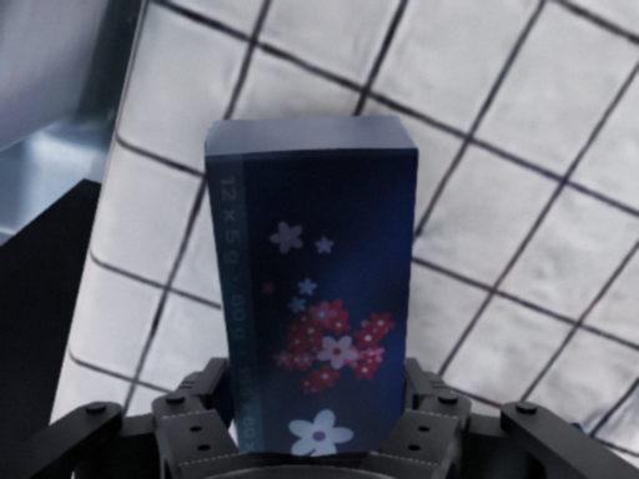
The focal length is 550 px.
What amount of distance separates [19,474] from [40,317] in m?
0.355

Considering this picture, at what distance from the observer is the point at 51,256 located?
49.7 centimetres

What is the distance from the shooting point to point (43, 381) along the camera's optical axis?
0.369m

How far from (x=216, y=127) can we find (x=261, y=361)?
6.7cm

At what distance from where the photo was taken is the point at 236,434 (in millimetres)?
165

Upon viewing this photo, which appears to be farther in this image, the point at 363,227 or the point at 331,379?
the point at 331,379

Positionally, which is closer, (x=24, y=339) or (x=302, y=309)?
(x=302, y=309)

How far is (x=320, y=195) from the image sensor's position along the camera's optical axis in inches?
5.32

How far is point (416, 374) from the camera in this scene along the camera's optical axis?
0.165 metres

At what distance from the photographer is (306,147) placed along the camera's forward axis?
0.132 meters

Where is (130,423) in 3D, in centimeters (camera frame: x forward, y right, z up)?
(14.0, -4.8, -4.7)

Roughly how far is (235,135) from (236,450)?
81 millimetres

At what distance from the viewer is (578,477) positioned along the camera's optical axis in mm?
106

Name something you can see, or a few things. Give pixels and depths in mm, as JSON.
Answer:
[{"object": "dark blue box", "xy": [312, 378], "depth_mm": 159}]

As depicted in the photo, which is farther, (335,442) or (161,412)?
(335,442)

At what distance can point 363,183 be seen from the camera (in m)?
0.134

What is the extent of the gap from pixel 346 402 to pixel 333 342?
22mm

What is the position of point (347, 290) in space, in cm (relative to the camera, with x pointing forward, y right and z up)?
(14.6, 0.8, -1.4)
